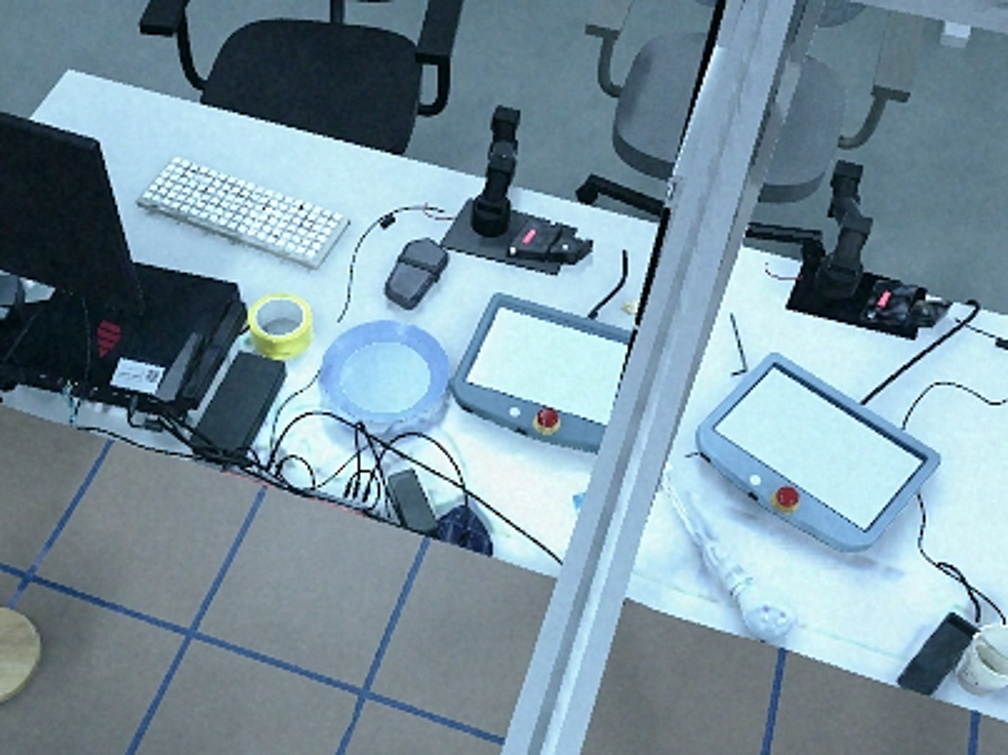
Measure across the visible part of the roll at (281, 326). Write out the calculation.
Real size ≈ 9.7 cm
Edge pixels: (250, 326), (312, 326)
Size in the image = 312 - 250 = 62 px
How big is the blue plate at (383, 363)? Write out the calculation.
Real size ≈ 20.3 cm
Edge pixels: (320, 371), (450, 371)
Size in the image = 450 - 320 = 130 px
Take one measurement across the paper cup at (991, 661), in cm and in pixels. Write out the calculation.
Real size ≈ 8.7 cm
Edge pixels: (991, 625), (991, 692)
Size in the image = 692 - 625 = 67 px
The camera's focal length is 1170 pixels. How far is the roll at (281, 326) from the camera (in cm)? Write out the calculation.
Depth = focal length · real size / size in the image = 1170 · 9.7 / 62 = 183.0 cm
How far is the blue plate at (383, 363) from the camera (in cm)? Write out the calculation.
Depth = focal length · real size / size in the image = 1170 · 20.3 / 130 = 182.7 cm
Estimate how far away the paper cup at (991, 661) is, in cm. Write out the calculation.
Depth = focal length · real size / size in the image = 1170 · 8.7 / 67 = 151.9 cm
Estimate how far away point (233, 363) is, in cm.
182.4
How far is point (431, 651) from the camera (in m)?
1.51
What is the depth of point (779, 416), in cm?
175.3
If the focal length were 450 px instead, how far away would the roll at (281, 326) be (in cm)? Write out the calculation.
Depth = focal length · real size / size in the image = 450 · 9.7 / 62 = 70.4 cm
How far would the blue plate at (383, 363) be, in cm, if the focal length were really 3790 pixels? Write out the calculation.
Depth = focal length · real size / size in the image = 3790 · 20.3 / 130 = 591.8 cm
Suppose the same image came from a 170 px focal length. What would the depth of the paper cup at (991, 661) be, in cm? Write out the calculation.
Depth = focal length · real size / size in the image = 170 · 8.7 / 67 = 22.1 cm
